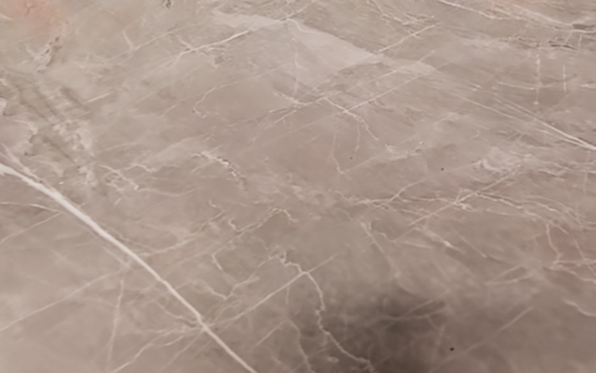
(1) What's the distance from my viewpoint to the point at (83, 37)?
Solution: about 0.323 meters
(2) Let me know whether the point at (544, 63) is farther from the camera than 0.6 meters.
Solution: no
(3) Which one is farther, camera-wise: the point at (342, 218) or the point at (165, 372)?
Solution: the point at (342, 218)
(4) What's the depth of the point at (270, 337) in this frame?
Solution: about 0.193 meters
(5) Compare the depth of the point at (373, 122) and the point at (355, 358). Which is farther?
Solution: the point at (373, 122)
